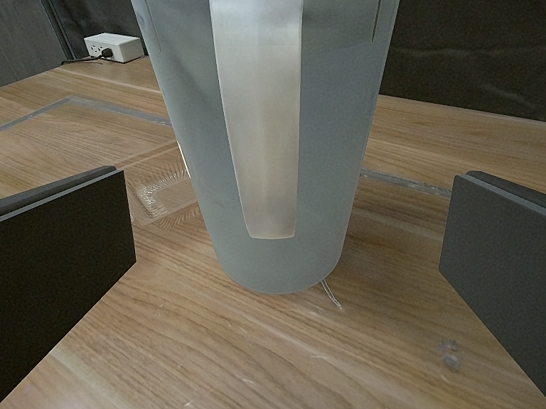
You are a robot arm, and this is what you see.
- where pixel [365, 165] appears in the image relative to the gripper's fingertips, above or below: above
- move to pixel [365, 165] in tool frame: 10.4 centimetres right, then 5.7 centimetres down, then 37.5 centimetres forward
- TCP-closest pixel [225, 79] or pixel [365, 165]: pixel [225, 79]
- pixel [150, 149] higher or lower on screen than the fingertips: higher
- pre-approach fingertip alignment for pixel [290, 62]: 0.0 centimetres right, then 4.5 centimetres up
